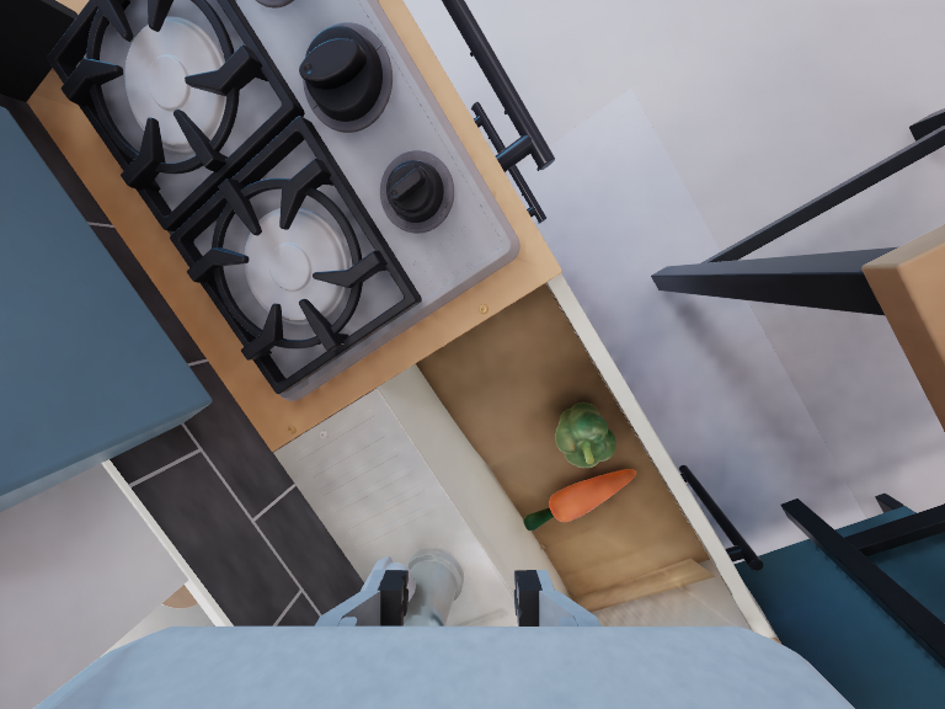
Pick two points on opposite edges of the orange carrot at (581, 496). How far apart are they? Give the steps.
True size ≈ 12.1 cm
Endpoints: (525, 525), (635, 470)
Apparent size = √((635 − 525)² + (525 − 470)²) = 123 px
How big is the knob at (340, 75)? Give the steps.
True size ≈ 4.7 cm
Endpoints: (315, 101), (372, 44)
Apparent size = √((372 − 315)² + (101 − 44)²) = 81 px
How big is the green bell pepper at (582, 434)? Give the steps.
True size ≈ 5.4 cm
Endpoints: (566, 409), (599, 461)
Apparent size = √((599 − 566)² + (461 − 409)²) = 62 px
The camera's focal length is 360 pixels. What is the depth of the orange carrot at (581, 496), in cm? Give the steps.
Depth = focal length × true size ÷ apparent size = 360 × 12.1 ÷ 123 = 35.4 cm
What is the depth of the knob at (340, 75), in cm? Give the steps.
Depth = focal length × true size ÷ apparent size = 360 × 4.7 ÷ 81 = 20.9 cm
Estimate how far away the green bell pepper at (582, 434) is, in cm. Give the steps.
Depth = focal length × true size ÷ apparent size = 360 × 5.4 ÷ 62 = 31.4 cm
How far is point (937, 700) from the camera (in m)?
0.463
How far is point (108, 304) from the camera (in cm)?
21.9
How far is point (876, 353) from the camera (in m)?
0.672
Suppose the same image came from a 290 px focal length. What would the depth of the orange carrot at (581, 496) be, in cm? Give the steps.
Depth = focal length × true size ÷ apparent size = 290 × 12.1 ÷ 123 = 28.5 cm
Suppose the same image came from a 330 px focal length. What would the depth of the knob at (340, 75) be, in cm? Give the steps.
Depth = focal length × true size ÷ apparent size = 330 × 4.7 ÷ 81 = 19.1 cm
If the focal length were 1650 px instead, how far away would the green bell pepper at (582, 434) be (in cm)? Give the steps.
Depth = focal length × true size ÷ apparent size = 1650 × 5.4 ÷ 62 = 143.7 cm
